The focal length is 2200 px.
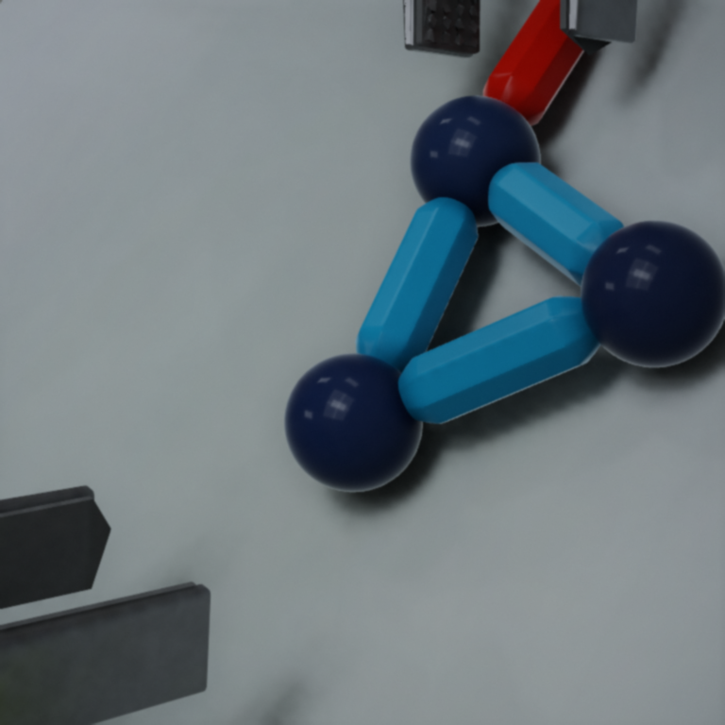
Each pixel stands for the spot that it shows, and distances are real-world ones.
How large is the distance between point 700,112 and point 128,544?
188 millimetres

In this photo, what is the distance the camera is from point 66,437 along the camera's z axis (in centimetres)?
62.9

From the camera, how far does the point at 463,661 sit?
1.637 feet

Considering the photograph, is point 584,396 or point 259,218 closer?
point 584,396

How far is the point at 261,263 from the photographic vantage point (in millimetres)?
627

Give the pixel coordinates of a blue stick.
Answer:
[540, 225]

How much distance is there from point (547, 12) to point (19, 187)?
0.212 meters

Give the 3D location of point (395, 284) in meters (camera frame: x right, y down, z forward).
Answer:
(0.008, -0.019, 0.548)

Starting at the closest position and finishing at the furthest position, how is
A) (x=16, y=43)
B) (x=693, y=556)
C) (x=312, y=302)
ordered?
(x=693, y=556)
(x=312, y=302)
(x=16, y=43)

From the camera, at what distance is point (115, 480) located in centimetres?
60.6

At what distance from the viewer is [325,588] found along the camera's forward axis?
53.7 centimetres

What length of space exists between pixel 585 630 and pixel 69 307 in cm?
24.0

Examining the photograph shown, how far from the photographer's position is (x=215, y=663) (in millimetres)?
542

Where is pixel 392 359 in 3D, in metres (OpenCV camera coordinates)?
(0.007, -0.001, 0.541)

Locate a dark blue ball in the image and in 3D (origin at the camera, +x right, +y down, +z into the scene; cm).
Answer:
[347, 411], at (-0.3, 1.2, 52.3)

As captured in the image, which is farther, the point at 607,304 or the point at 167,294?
the point at 167,294

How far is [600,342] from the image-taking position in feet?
1.663

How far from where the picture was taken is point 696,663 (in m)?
0.464
